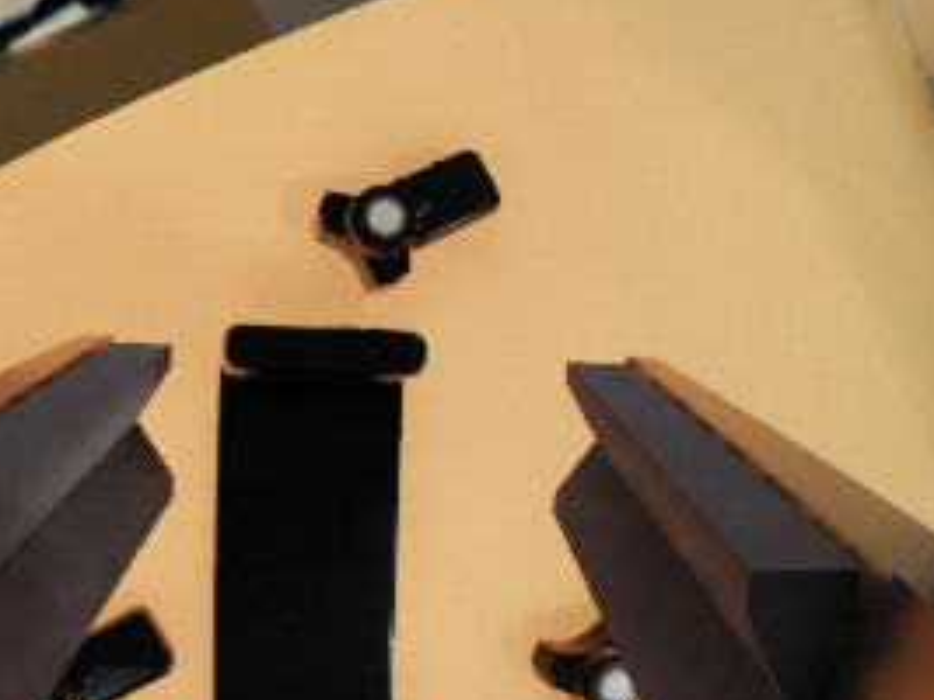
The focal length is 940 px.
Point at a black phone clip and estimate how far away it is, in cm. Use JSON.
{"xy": [292, 554], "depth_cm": 14.8}
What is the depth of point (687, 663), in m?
0.067
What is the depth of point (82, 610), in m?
0.077
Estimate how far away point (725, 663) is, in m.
0.063
